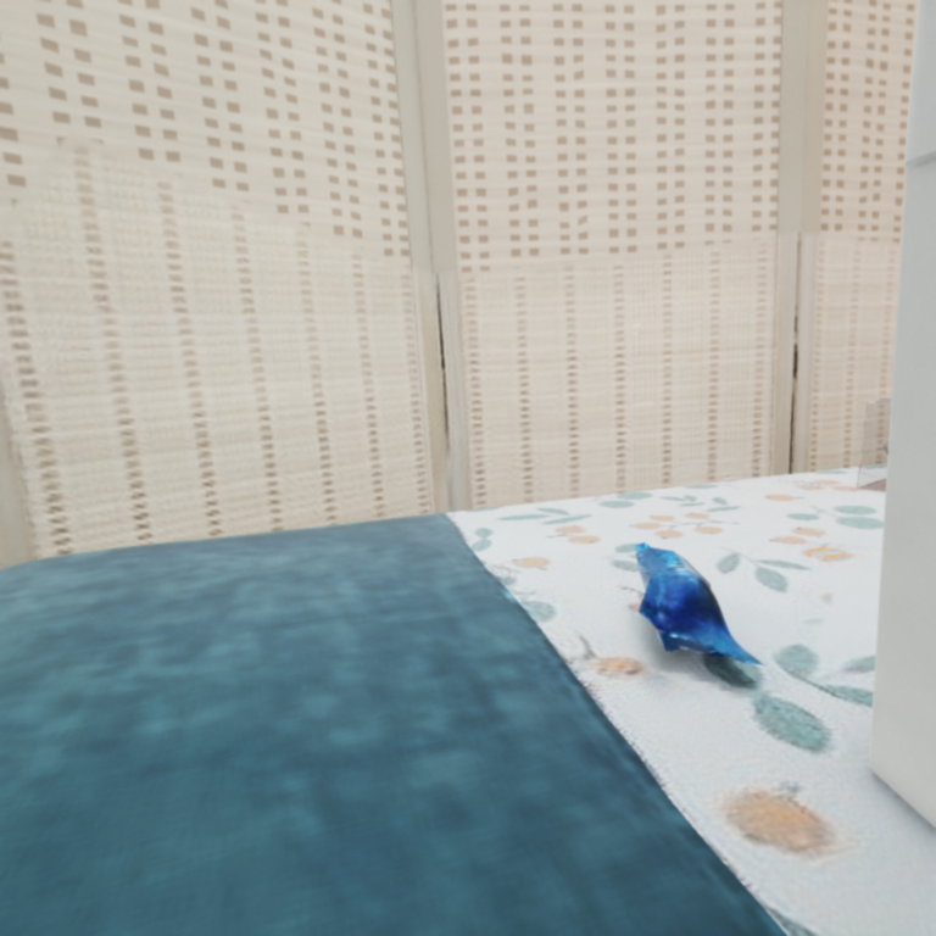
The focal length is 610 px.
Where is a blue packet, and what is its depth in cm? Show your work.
Location: (666, 575)
Endpoints: (658, 633), (713, 595)
Span in the image = sqrt((713 - 658)^2 + (633 - 595)^2) = 67 px
Real span: about 3.1 cm
Depth = focal length * real span / span in the image = 610 * 3.1 / 67 = 28.2 cm
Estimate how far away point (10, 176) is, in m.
0.519
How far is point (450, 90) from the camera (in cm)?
75.4
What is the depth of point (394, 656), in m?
0.298
